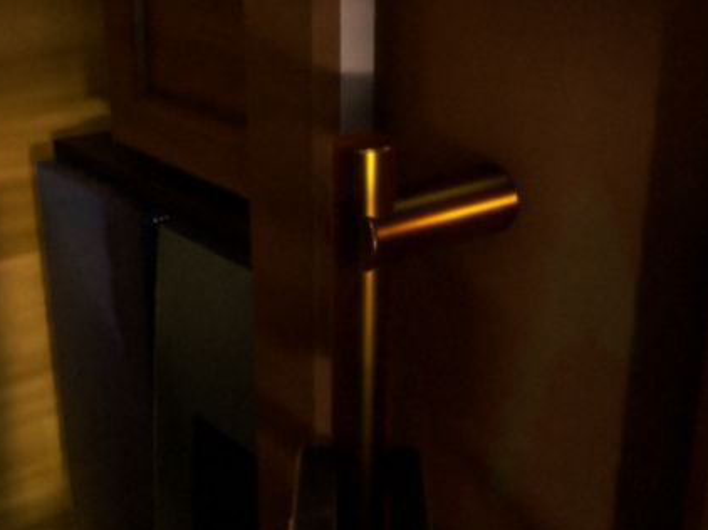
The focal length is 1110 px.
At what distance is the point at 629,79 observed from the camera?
0.543 feet

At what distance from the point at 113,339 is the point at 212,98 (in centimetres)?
23.6

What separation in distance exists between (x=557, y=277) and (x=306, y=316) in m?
0.071

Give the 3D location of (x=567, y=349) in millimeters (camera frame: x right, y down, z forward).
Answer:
(36, 14, 185)

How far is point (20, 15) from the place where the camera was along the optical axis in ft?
3.048

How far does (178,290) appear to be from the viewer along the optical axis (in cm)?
78.2

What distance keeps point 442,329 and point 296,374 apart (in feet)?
0.165

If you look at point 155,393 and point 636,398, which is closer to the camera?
point 636,398

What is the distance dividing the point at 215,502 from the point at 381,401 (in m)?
0.634

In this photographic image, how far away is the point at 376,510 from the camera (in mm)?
184

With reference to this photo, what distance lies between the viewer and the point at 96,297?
35.24 inches

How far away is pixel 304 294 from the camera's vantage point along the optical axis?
0.774 ft

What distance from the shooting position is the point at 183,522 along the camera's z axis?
832 millimetres

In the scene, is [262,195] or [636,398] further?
[262,195]

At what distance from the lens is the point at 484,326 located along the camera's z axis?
7.78 inches

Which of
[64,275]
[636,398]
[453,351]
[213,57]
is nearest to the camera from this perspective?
[636,398]

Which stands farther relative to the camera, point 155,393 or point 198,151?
point 155,393

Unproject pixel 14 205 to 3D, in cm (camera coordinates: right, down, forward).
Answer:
(-29.8, -5.2, 97.5)

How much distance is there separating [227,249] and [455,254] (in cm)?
55.7

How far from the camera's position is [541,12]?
17.2 cm

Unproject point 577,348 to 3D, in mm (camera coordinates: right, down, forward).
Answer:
(37, 14, 184)

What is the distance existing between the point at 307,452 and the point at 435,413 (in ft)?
0.123

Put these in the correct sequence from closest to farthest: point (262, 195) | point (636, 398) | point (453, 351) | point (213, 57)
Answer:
point (636, 398) → point (453, 351) → point (262, 195) → point (213, 57)
